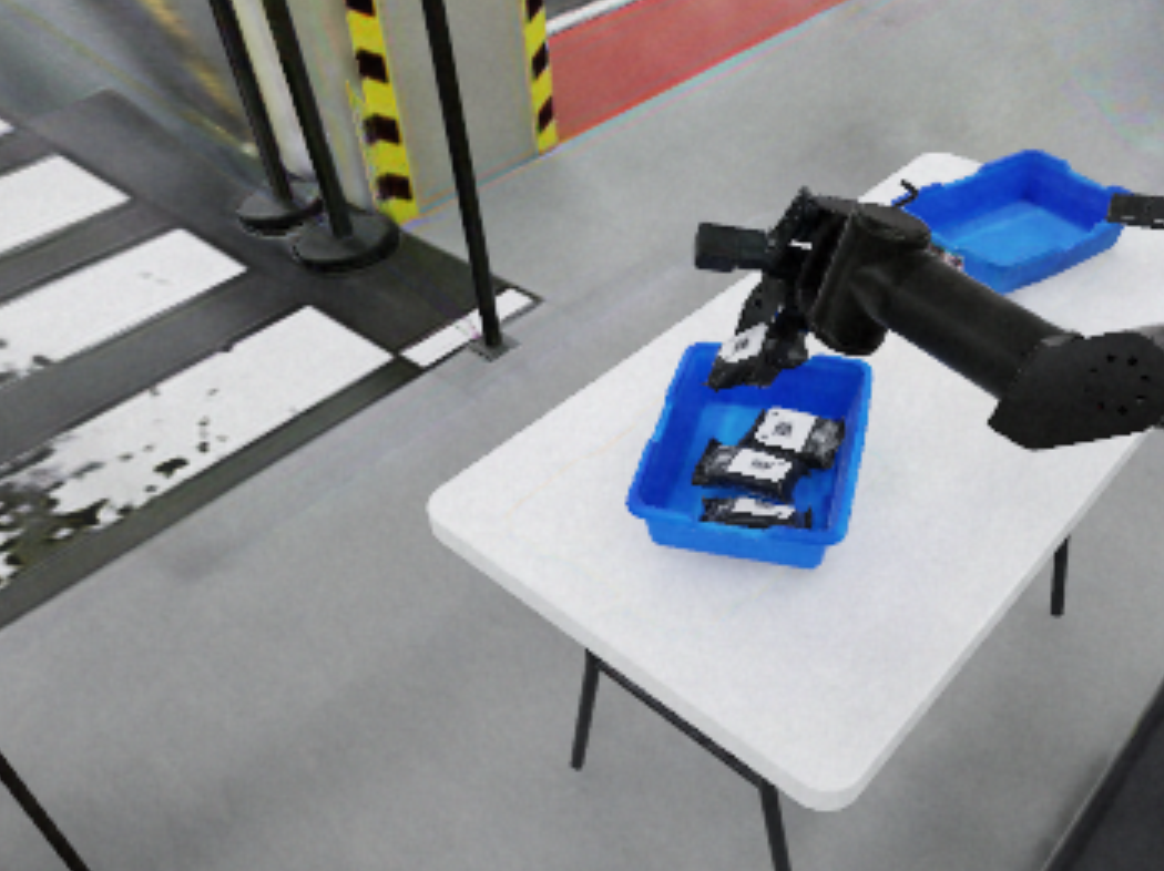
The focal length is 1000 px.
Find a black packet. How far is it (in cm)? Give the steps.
Pixel: (779, 427)
Edges: (745, 432), (840, 444)
Size in the image = sqrt((840 - 745)^2 + (444 - 432)^2) = 96 px
Real size: about 11.6 cm
Depth = focal length * real size / size in the image = 1000 * 11.6 / 96 = 120.8 cm
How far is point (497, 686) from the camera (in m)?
1.912
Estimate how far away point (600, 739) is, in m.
1.818
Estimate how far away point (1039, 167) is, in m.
1.614
